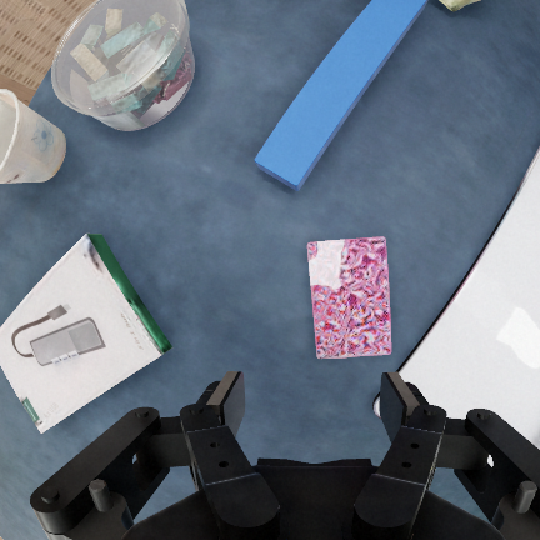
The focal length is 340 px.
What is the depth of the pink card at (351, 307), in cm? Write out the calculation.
Actual size ≈ 8.6 cm
Endpoints: (346, 238), (355, 355)
Apparent size = sqrt((355 - 346)^2 + (355 - 238)^2) = 117 px
Distance = focal length * actual size / apparent size = 340 * 8.6 / 117 = 25.0 cm
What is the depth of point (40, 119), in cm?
17.6
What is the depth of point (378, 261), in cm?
23.1
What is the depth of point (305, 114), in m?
0.20
